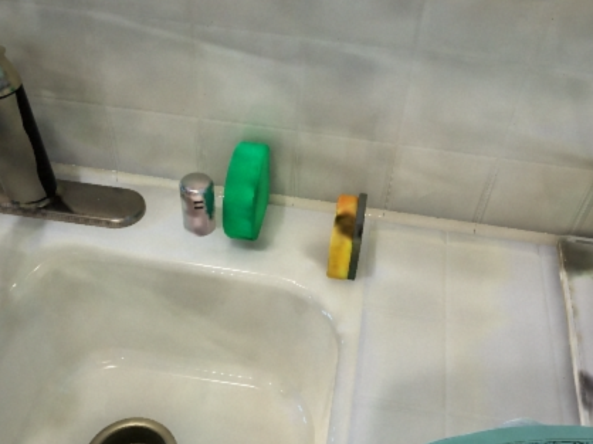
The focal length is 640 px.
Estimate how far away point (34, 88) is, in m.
0.725
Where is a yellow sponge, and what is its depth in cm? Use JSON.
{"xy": [351, 227], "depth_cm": 68.3}
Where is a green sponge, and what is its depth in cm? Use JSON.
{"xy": [251, 173], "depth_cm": 68.4}
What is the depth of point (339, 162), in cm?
73.8
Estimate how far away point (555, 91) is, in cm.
63.5
